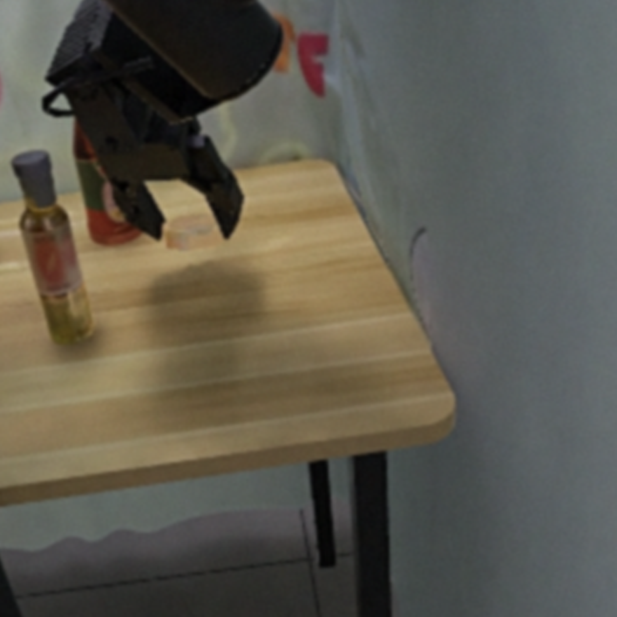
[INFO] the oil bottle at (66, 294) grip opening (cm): 4.2
